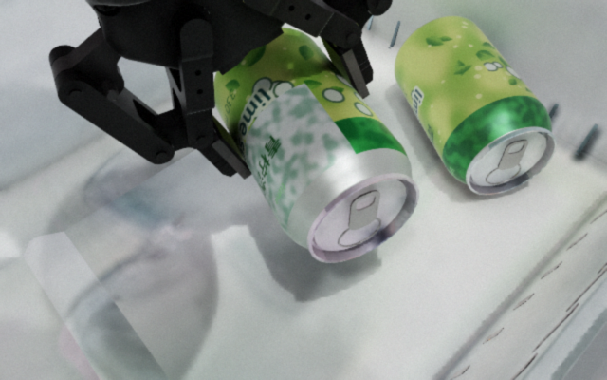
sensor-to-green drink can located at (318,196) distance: 20cm
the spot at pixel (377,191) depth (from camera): 20cm
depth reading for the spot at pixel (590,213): 30cm
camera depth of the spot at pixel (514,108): 27cm
